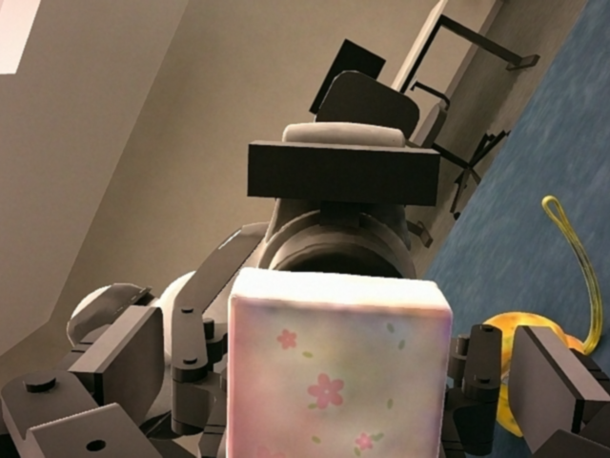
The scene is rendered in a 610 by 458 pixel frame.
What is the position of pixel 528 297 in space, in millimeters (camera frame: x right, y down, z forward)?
(194, 59, 514)

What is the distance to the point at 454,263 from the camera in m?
0.764

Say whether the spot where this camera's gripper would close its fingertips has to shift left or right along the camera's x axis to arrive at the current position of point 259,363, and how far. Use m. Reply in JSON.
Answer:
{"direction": "left", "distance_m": 0.018}

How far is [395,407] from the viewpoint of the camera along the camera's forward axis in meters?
0.139

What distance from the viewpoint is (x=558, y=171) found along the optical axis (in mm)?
589

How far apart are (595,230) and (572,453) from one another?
42.9cm

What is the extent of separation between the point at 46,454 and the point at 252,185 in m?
0.215

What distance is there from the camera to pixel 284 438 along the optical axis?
0.143 metres

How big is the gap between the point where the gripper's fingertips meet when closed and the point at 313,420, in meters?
0.020

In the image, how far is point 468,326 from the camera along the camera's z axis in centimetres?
61.2

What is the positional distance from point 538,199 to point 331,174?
1.286 ft

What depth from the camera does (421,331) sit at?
13.5 cm

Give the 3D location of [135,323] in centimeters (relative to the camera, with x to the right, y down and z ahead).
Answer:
(-3.7, 2.1, 13.1)

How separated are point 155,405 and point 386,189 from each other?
550 mm

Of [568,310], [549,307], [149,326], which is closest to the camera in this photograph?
[149,326]

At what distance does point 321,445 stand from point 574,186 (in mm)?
470

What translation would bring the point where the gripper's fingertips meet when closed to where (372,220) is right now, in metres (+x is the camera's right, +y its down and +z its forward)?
(0.027, -0.033, 0.159)

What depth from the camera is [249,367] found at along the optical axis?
139 mm

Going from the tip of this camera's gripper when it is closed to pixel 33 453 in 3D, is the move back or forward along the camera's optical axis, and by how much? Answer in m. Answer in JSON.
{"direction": "back", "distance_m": 0.070}

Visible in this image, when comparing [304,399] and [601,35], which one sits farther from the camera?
[601,35]

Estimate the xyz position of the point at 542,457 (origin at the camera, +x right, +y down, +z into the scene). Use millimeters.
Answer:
(31, 30, 77)

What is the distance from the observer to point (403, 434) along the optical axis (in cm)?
14.1

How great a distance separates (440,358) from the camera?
0.446 ft

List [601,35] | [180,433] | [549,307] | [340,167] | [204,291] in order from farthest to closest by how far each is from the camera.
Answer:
[601,35] → [549,307] → [204,291] → [340,167] → [180,433]

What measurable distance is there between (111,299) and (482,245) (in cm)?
45.1

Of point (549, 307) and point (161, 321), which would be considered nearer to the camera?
point (161, 321)
